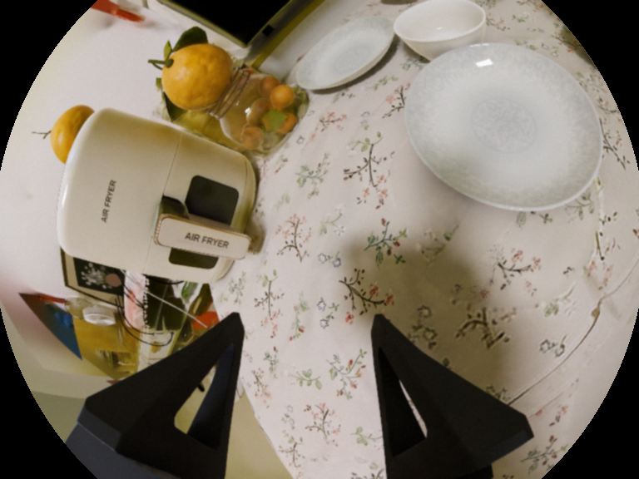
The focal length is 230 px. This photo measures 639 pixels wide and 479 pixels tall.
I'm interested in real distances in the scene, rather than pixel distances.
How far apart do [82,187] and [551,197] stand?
16.16 inches

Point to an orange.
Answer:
(199, 65)

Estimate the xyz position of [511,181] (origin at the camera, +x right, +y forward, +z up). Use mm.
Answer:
(136, 115, 41)

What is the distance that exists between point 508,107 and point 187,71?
320 mm

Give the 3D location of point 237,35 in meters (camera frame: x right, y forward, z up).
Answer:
(-0.137, 0.248, 0.341)

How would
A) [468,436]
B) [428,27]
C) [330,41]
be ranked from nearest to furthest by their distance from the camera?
[468,436]
[428,27]
[330,41]

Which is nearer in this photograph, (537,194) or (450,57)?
(537,194)

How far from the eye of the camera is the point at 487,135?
0.132 meters

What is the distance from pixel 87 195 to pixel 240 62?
306 millimetres

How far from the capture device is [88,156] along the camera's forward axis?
0.462 feet

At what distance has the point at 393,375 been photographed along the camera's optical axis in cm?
7.7

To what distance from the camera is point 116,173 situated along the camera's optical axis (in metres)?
0.171

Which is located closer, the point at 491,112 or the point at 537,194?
the point at 537,194

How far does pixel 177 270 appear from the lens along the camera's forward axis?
274mm

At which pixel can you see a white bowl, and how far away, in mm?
(425, 36), 174 mm

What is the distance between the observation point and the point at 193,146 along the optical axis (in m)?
0.249

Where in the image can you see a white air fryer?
[124,205]

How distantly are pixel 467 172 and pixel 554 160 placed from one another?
7.7 cm

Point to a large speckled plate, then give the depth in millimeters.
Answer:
[517,128], 114 millimeters

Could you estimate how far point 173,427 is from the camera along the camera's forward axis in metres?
0.036

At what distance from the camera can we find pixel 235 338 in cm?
8.7
